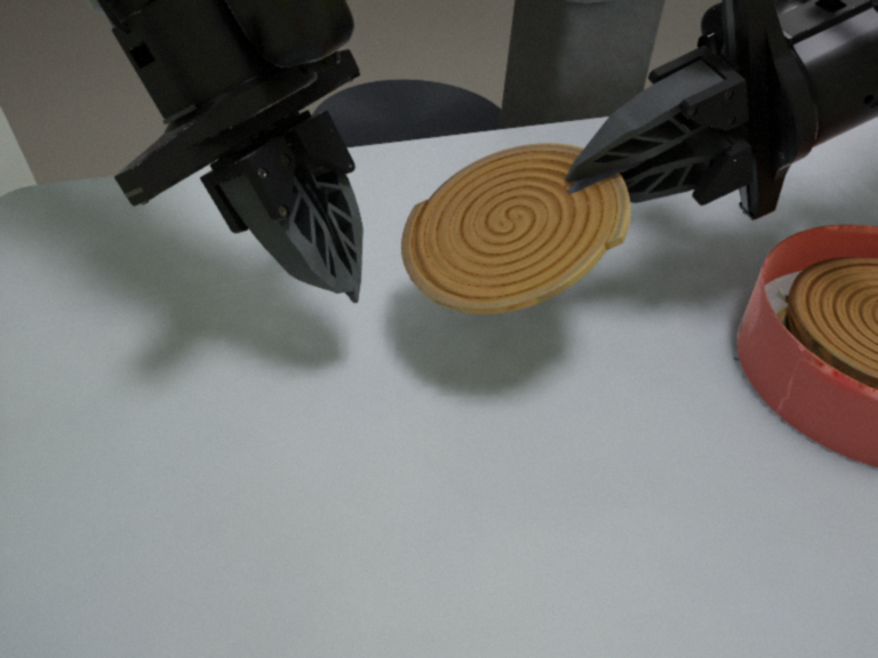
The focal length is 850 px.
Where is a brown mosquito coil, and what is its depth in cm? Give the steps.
Pixel: (518, 266)
Endpoints: (411, 280), (620, 175)
Size in the image = √((620 - 411)² + (280 - 175)²) = 234 px
Actual size ≈ 12.0 cm
Distance = focal length · actual size / size in the image = 850 · 12.0 / 234 = 43.6 cm
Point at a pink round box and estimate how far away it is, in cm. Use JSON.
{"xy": [796, 375], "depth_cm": 44.8}
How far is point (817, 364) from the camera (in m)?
0.433
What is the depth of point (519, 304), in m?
0.404
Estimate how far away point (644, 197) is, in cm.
45.7
